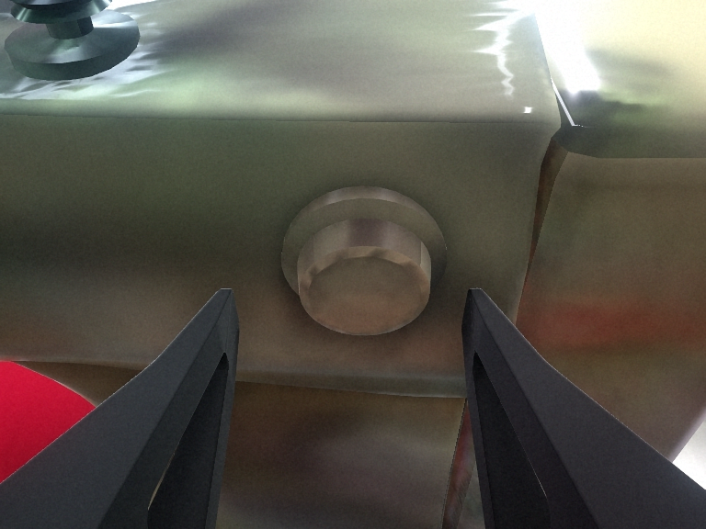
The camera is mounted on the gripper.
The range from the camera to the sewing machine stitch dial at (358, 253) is thirteen centimetres.
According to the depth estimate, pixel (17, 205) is fourteen centimetres from the camera.
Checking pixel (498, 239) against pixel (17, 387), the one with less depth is pixel (498, 239).
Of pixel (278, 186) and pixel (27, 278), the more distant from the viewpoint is pixel (27, 278).
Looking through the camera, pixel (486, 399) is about thirteen centimetres away.
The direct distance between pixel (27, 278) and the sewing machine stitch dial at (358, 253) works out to nine centimetres.
